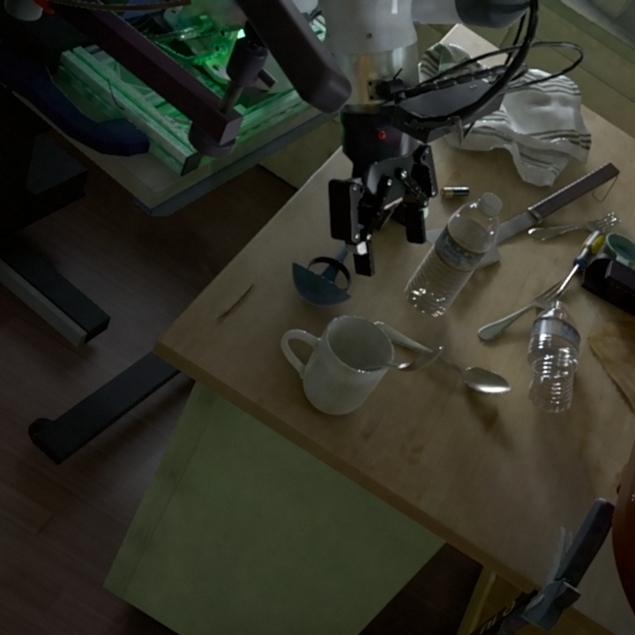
Q: How much is the width of the clear plastic water bottle at x=472, y=245?
A: Around 2.4 in across.
